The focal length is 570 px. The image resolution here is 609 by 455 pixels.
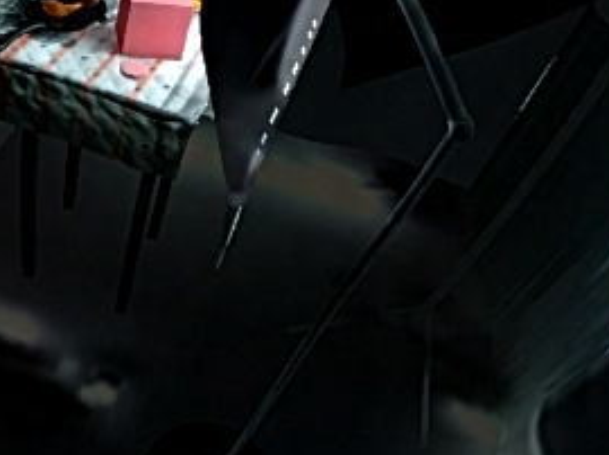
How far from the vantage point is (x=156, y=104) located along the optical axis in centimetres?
76.9

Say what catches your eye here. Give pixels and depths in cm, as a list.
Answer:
- pink cube (159, 7): 77.8 cm

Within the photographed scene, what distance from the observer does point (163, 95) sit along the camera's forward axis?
30.99 inches

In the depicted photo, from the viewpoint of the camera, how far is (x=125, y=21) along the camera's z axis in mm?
792

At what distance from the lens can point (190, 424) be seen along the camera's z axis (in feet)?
4.053

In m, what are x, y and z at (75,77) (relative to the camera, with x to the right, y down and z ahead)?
(-0.325, -0.214, 0.748)

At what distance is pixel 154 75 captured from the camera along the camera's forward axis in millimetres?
814

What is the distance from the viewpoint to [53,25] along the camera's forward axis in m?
0.783

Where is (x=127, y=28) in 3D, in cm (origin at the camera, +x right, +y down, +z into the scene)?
(-26.1, -29.8, 78.5)

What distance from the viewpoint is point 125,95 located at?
2.491ft

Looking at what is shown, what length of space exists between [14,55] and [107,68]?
0.471 feet

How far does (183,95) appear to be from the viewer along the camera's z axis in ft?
2.637
